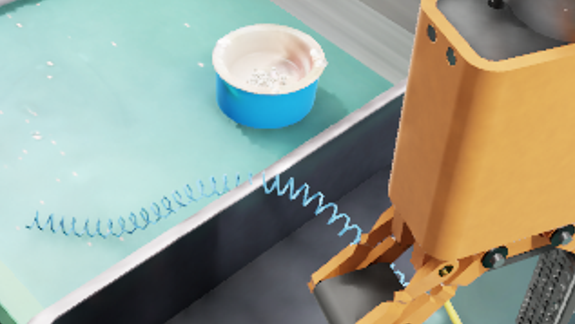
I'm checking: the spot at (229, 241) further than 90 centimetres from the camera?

no

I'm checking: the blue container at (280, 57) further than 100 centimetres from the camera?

no

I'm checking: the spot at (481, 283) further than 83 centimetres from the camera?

no

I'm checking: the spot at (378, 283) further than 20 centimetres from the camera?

yes

